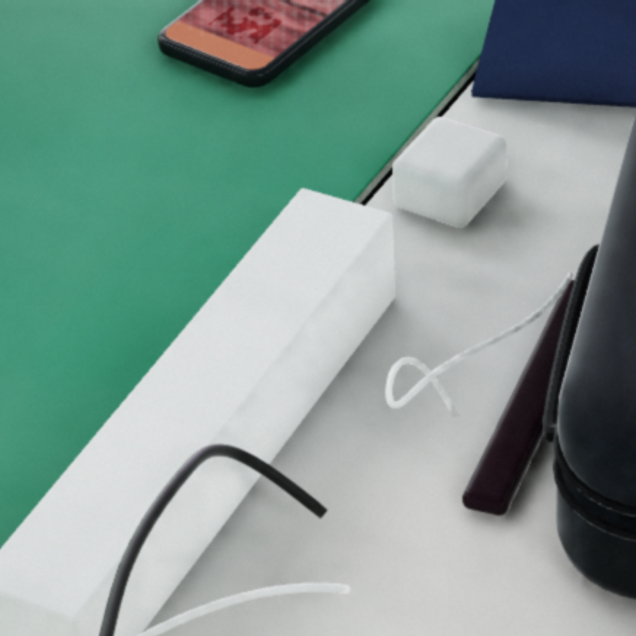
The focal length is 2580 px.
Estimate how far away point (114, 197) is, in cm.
122.6
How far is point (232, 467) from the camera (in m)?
1.055
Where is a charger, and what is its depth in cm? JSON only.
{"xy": [444, 177], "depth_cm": 119.3}
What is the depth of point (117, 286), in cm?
117.6
